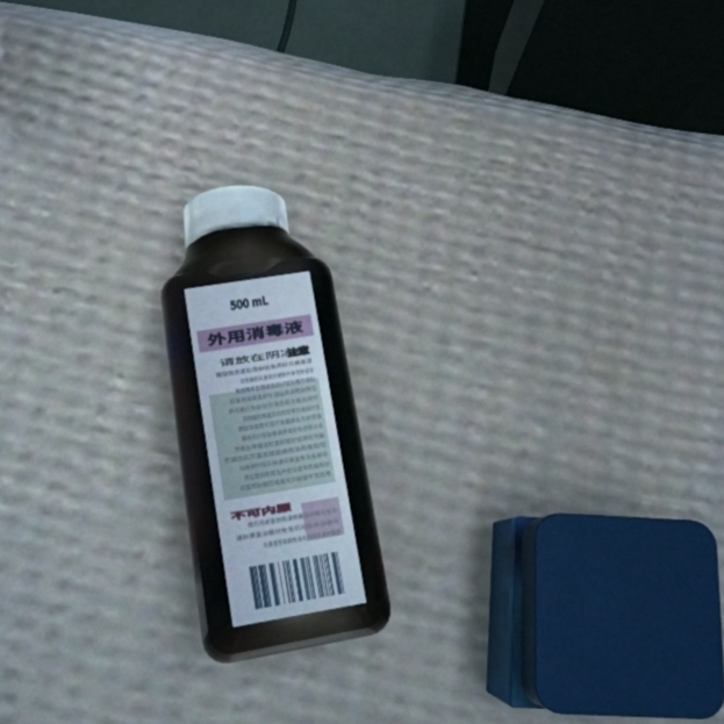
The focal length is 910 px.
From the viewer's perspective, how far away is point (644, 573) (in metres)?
0.297

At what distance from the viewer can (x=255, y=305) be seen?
1.021 feet

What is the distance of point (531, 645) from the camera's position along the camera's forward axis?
0.963 feet

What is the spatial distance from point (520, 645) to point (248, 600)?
3.68 inches

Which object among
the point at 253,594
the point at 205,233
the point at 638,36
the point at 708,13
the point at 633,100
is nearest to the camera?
the point at 253,594

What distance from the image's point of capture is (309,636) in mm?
290

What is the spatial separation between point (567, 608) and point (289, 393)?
0.114 metres

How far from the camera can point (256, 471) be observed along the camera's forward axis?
0.977 feet

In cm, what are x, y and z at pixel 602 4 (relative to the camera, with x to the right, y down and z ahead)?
(16.4, -24.4, 60.6)

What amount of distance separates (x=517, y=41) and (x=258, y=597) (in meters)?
0.576

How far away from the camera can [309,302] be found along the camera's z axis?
31.3cm

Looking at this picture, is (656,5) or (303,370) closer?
(303,370)

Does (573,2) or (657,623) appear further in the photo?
(573,2)

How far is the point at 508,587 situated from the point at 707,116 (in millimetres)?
896

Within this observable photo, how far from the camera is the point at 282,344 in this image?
30.9 centimetres

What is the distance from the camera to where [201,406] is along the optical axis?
11.88 inches

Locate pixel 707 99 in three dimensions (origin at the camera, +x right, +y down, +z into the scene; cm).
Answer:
(41.2, -31.4, 105.9)
